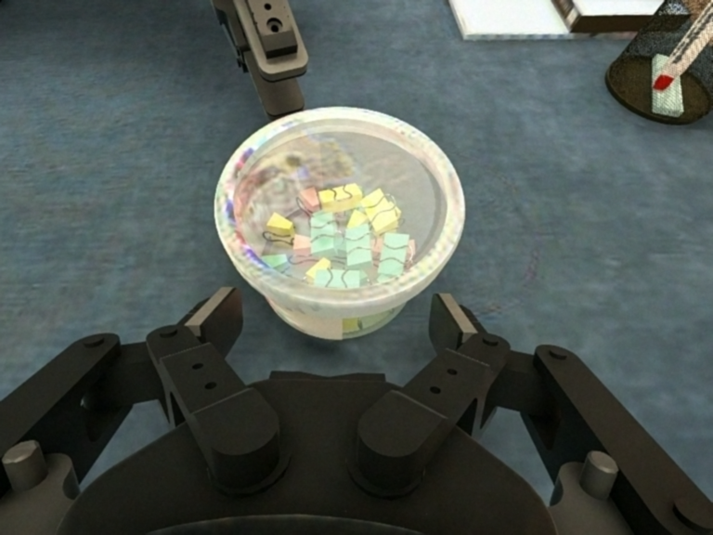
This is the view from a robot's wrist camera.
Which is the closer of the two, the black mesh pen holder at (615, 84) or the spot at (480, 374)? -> The spot at (480, 374).
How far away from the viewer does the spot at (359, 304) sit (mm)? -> 112 millimetres.
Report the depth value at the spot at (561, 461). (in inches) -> 3.2 inches.
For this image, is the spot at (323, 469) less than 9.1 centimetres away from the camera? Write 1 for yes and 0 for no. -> 1
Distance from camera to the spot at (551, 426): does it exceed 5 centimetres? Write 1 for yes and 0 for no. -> 1
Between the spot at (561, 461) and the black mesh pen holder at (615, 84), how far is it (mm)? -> 312 millimetres.
